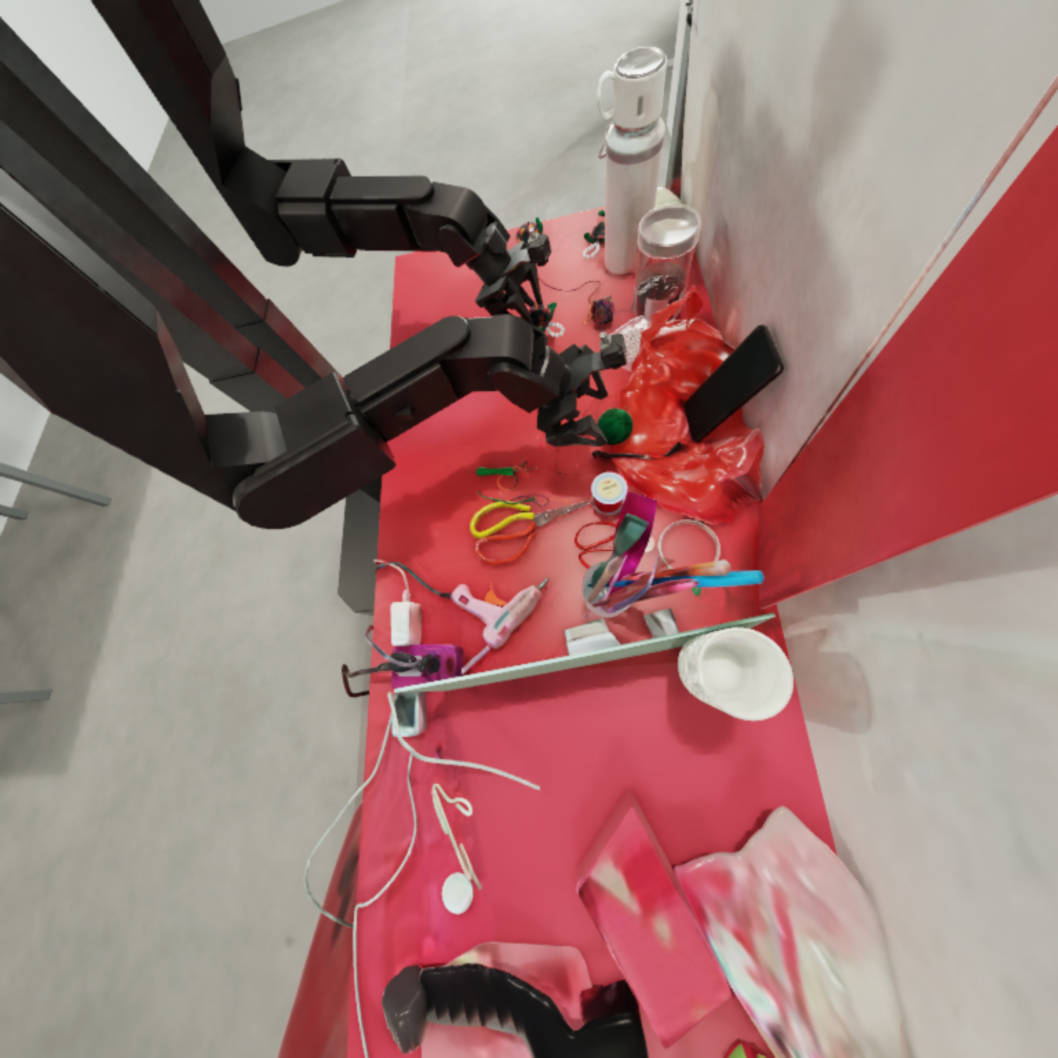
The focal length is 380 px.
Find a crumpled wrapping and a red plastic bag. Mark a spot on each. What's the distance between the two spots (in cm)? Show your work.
Crumpled wrapping: at (795, 989), depth: about 37.0 cm
Red plastic bag: at (726, 475), depth: about 54.1 cm
Offset across the image: about 52.2 cm
Depth offset = 54.1 - 37.0 = 17.1 cm
Straight-line distance = sqrt(offset across the image^2 + depth offset^2) = sqrt(52.2^2 + 17.1^2) = 54.9 cm
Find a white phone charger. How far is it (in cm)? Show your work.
Pixel: (402, 613)
Edges: (406, 589), (406, 646)
Span in pixels = 646 - 589 = 57 px
True span: about 8.3 cm
Distance = focal length * true span / span in pixels = 380 * 8.3 / 57 = 55.3 cm
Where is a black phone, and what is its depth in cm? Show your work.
Pixel: (744, 380)
Edges: (689, 429), (774, 344)
Span in pixels = sqrt((774 - 689)^2 + (429 - 344)^2) = 120 px
True span: about 15.9 cm
Distance = focal length * true span / span in pixels = 380 * 15.9 / 120 = 50.4 cm
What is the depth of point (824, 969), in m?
0.368
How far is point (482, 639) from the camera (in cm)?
56.9
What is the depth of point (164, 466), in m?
0.346
